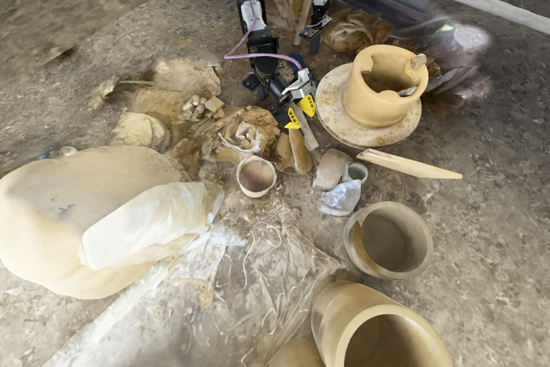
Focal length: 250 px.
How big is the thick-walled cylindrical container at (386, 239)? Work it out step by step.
Physical span ~ 25.8 cm
Opposite edges: (388, 201), (388, 279)
Span in pixels = 279 - 201 = 78 px
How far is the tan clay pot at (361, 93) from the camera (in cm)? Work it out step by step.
Physical span ~ 32.1 cm
Opposite edges: (372, 125), (398, 47)
Span in pixels = sqrt((398 - 372)**2 + (125 - 47)**2) = 82 px
Distance = focal length * physical span / span in pixels = 250 * 32.1 / 82 = 97.9 cm
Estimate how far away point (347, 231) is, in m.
0.97
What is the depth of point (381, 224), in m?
1.04
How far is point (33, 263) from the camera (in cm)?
67.5
